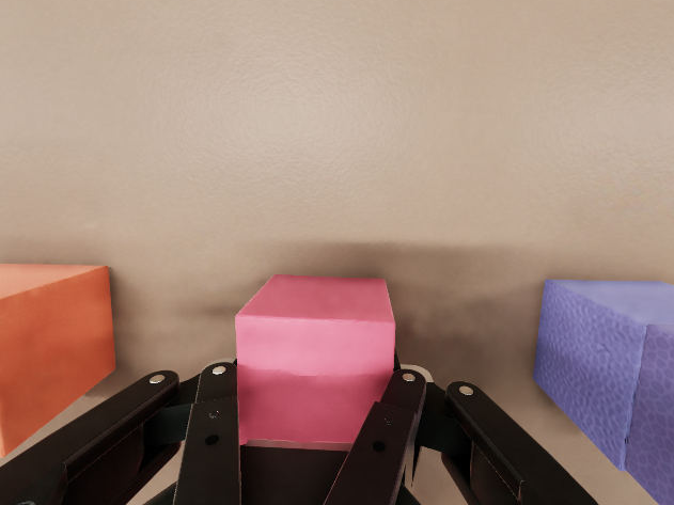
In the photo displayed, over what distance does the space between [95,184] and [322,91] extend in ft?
0.43

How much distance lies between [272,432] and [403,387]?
5.6 cm

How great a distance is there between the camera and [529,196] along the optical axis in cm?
15.9

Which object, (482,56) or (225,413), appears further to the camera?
(482,56)

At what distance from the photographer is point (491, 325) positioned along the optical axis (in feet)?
0.57

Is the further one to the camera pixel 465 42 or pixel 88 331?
pixel 88 331

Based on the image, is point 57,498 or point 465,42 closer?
point 57,498

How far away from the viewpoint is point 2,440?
0.441 feet

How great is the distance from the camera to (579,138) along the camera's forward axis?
0.497ft

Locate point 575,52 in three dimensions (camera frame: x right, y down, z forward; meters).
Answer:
(0.118, -0.099, 0.143)

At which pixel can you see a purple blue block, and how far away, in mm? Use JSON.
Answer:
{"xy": [596, 378], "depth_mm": 132}

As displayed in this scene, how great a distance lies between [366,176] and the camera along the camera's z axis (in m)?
0.16

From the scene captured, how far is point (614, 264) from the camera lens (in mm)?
163

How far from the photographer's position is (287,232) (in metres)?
0.17

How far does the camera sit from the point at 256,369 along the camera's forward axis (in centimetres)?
12.3

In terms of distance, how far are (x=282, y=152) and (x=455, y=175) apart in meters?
0.09

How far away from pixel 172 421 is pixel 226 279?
0.263 feet

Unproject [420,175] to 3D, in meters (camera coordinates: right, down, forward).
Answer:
(0.044, -0.041, 0.160)
